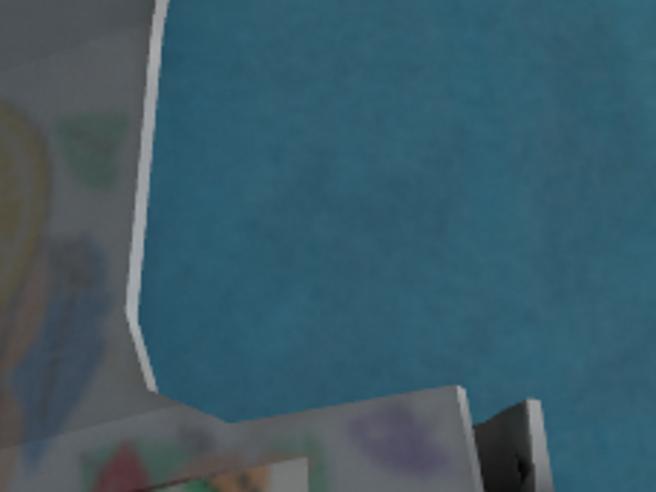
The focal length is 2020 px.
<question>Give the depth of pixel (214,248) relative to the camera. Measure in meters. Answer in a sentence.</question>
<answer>In camera coordinates, pixel (214,248) has a depth of 0.355 m.</answer>
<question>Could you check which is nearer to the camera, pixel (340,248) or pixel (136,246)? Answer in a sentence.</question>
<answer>Between pixel (340,248) and pixel (136,246), the one more in the foreground is pixel (136,246).</answer>
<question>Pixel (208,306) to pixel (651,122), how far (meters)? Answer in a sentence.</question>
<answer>In the real scene, pixel (208,306) and pixel (651,122) are separated by 0.091 m, point to point.</answer>
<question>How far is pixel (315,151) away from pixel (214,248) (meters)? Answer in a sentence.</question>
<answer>The straight-line distance between pixel (315,151) and pixel (214,248) is 0.027 m.</answer>
